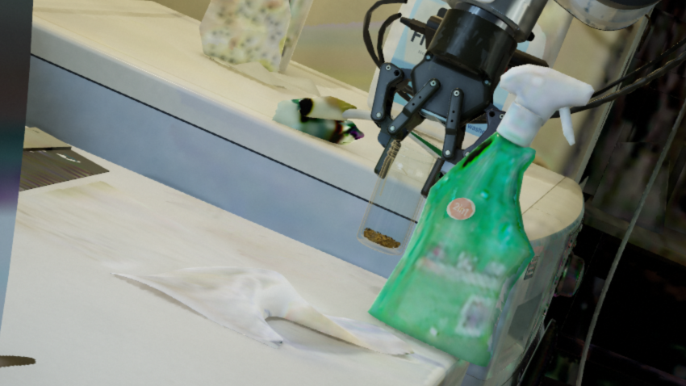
**Question:** In this picture, how far from the camera is the surface at (499, 200)? I need it in metres.
**Answer:** 1.51 meters

**Question:** In this picture, how far from the camera is the green spray bottle at (469, 232)? I need it in metres.
**Answer:** 1.50 meters

**Question:** In this picture, how far from the camera is the white cloth at (223, 300)? I need it in metres.
**Answer:** 1.37 meters

